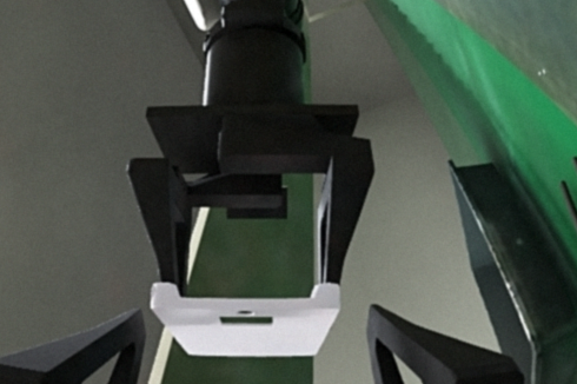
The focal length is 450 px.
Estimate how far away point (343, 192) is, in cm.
19.5
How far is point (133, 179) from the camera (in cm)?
19.3
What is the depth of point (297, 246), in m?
0.871
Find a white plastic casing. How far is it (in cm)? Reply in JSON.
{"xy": [294, 330], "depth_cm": 17.3}
